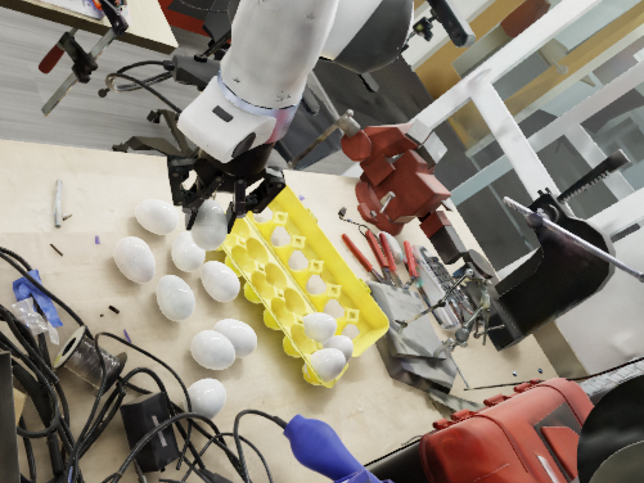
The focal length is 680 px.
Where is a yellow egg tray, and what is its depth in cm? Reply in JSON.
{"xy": [287, 283], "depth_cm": 102.7}
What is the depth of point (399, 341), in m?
1.14
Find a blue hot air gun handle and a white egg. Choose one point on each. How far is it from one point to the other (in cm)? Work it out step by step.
Blue hot air gun handle: at (324, 441), depth ≈ 79.0 cm
White egg: at (214, 224), depth ≈ 81.1 cm
Offset across the image ≈ 28.3 cm
Depth offset = 81.1 - 79.0 = 2.1 cm
Straight-line distance = sqrt(offset across the image^2 + depth offset^2) = sqrt(28.3^2 + 2.1^2) = 28.4 cm
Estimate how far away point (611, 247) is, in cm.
137.1
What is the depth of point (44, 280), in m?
0.76
